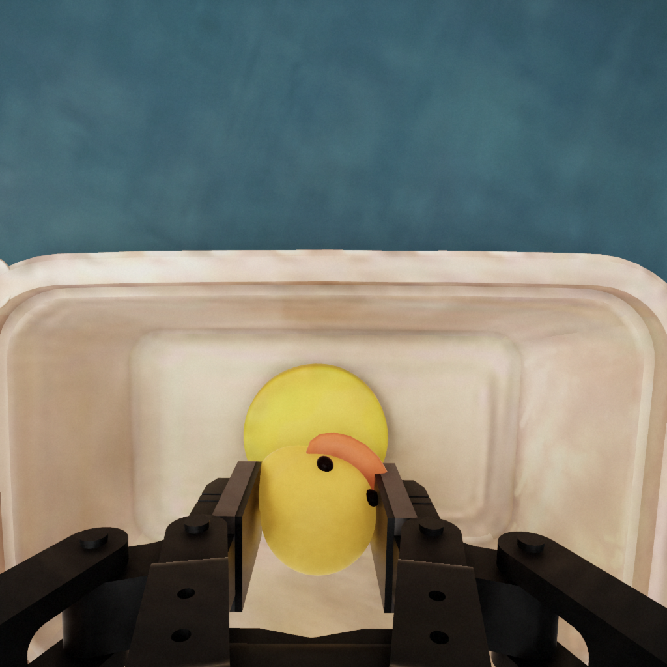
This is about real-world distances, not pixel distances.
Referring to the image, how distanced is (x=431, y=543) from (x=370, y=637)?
2.8 cm

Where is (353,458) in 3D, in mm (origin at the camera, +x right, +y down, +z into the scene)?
(5, 33, 138)

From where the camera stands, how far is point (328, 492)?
0.412 ft

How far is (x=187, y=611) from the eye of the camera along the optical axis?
0.236 feet

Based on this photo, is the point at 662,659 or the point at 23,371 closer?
the point at 662,659

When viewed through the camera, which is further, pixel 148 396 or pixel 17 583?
pixel 148 396

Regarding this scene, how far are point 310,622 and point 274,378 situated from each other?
2.96 inches

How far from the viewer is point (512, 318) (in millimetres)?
162

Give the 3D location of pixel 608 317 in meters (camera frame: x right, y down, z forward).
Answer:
(0.073, -0.004, 0.140)

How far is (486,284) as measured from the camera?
130 mm

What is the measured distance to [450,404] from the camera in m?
0.184

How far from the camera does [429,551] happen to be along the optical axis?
99 millimetres

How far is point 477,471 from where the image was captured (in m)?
0.187

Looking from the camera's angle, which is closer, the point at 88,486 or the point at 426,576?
the point at 426,576

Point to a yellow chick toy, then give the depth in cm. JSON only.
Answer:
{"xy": [326, 496], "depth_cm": 12.5}

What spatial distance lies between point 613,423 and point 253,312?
106 millimetres

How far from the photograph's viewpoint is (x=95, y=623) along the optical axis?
0.313 ft
